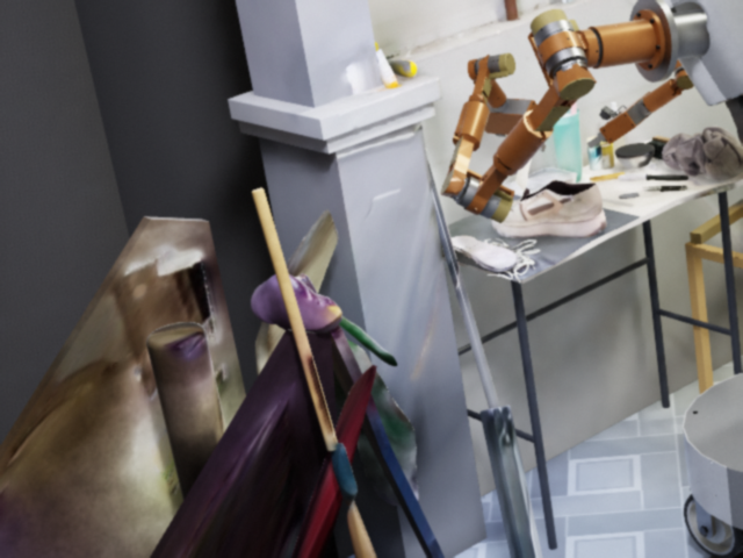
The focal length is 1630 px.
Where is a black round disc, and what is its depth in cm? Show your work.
Location: (630, 155)
Edges: (616, 155), (652, 155)
Size in the image = 652 - 616 = 36 px
Actual size ≈ 8.6 cm
Distance = focal length · actual size / size in the image = 1630 · 8.6 / 36 = 389.4 cm
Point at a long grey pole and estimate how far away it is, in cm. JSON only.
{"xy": [499, 436], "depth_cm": 356.8}
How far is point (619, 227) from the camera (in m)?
3.680
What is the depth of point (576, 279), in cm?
417.9
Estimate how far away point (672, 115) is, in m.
4.265
